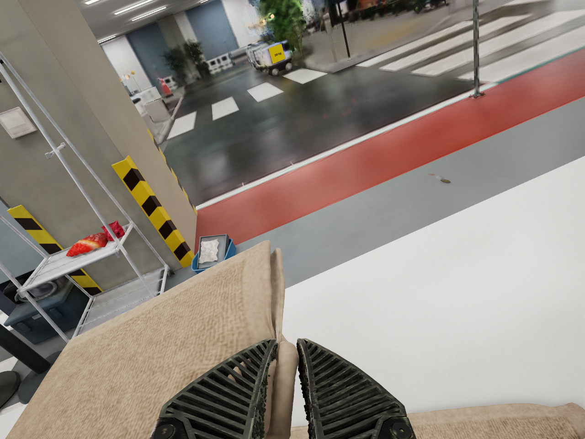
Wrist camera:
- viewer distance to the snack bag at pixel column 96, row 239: 68.7 inches
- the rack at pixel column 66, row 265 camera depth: 66.6 inches
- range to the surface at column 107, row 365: 7.5 inches
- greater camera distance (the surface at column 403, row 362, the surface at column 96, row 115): the surface at column 96, row 115
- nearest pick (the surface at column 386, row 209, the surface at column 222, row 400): the surface at column 222, row 400
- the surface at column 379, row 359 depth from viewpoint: 14.9 inches
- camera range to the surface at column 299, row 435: 13.0 inches
